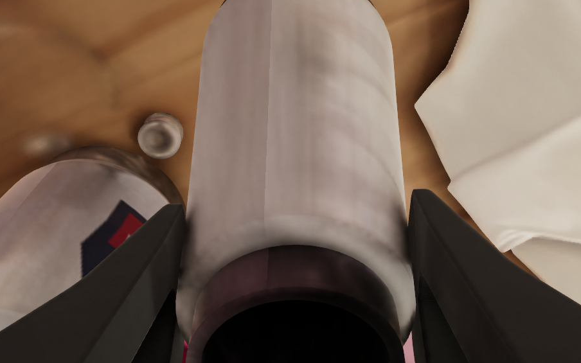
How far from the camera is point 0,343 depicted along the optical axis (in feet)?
0.260

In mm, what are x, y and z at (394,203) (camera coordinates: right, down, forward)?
(17, 4, 124)

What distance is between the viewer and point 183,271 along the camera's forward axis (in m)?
0.115

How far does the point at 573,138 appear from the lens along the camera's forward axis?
0.297 metres

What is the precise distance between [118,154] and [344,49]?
0.196 meters

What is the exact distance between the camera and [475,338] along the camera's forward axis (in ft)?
0.275

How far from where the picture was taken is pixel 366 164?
0.125 meters

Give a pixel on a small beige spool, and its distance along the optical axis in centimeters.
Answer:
(162,141), 32.3 centimeters

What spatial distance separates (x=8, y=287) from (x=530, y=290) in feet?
0.592

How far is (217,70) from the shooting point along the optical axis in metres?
0.159

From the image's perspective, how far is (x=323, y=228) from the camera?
0.107 m

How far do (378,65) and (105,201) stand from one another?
0.496ft

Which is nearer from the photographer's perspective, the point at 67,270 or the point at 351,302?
the point at 351,302

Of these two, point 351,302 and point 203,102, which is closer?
point 351,302

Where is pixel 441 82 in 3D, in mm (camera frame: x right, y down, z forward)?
(60, -39, 299)

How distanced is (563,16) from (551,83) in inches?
1.03

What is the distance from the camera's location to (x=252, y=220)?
10.9 cm

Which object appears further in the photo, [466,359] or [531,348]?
[466,359]
